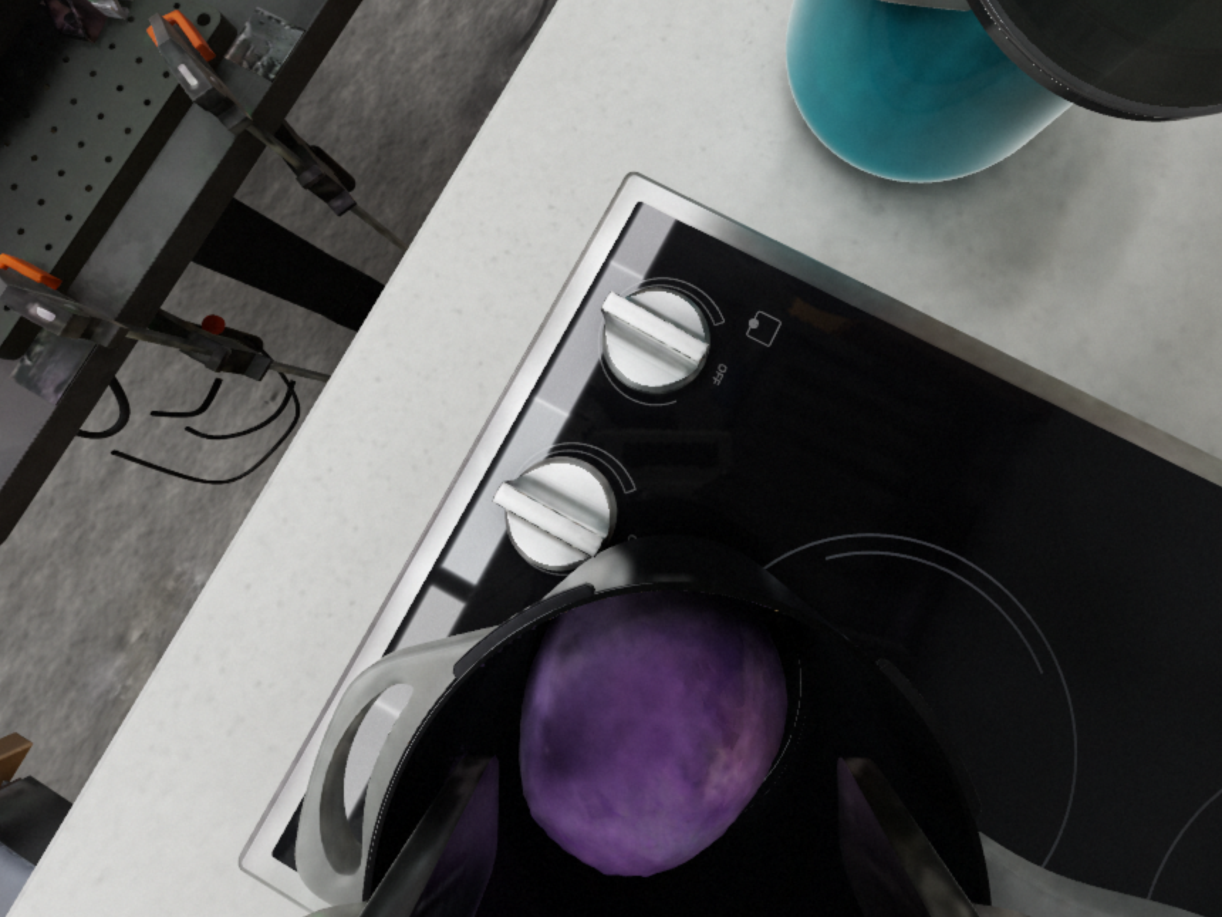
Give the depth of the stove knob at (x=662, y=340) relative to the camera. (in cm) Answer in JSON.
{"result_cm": 14.6}
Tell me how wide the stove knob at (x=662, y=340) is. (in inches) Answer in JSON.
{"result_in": 1.6}
